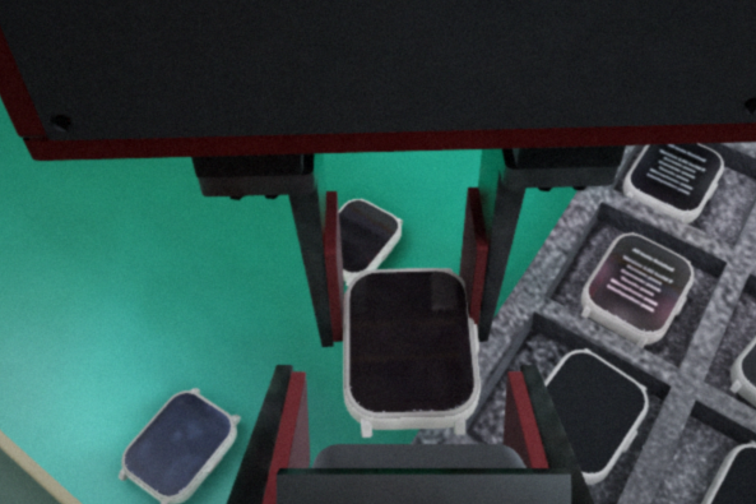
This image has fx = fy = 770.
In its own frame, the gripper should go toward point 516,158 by 0.025 meters right and 0.052 meters up.
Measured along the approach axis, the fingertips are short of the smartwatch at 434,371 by 0.041 meters.
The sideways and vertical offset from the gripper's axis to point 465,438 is 0.025 meters right and 0.083 meters down.
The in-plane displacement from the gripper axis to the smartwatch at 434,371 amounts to 0.008 meters right and 0.016 meters down.
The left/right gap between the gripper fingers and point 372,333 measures 0.009 meters left.
